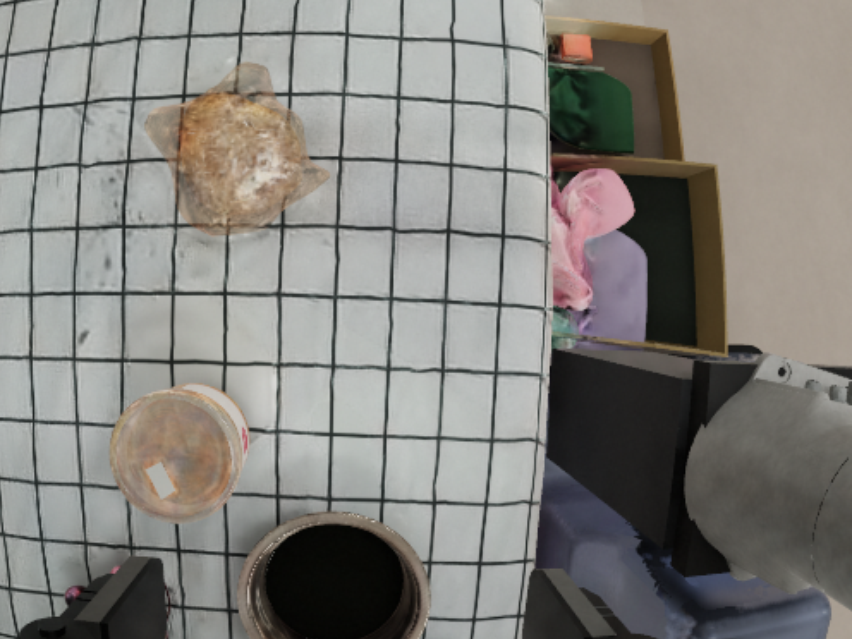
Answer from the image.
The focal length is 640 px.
Should the TCP slide left or right to align with the plastic wrapped bread bun at (x=260, y=160)? Format: JSON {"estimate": "left"}
Before grasping, in my camera's picture, do I need to go up or down to point straight at the plastic wrapped bread bun at (x=260, y=160)? Format: JSON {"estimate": "up"}
Left of the end effector or right of it, where's the spot at (x=686, y=559)? Format: JSON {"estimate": "right"}
